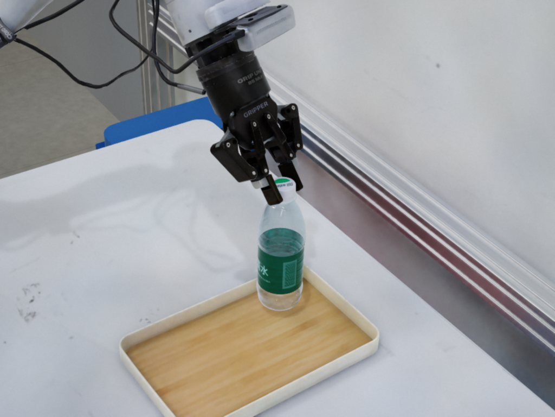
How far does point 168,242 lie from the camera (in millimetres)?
1377

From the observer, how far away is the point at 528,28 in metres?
1.25

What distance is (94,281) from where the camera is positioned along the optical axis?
1300 millimetres

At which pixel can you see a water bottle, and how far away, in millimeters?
(275, 256), 1159 millimeters

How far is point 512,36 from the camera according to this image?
1282mm

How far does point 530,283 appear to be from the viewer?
1.34 meters

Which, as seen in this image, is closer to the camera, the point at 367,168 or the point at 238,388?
the point at 238,388

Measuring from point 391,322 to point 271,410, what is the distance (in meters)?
0.23

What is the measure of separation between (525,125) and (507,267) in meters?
0.21

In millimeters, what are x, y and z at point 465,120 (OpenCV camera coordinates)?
(292, -136, 1418)

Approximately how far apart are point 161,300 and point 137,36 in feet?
4.25

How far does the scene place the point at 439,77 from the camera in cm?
144.0

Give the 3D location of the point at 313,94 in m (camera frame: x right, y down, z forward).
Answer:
(0.068, -0.220, 1.765)

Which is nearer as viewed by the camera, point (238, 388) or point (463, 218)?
point (238, 388)

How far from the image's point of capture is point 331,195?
5.975 ft

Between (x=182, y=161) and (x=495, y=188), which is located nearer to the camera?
(x=495, y=188)

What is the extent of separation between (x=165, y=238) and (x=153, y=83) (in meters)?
0.89

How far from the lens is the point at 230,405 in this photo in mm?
1113
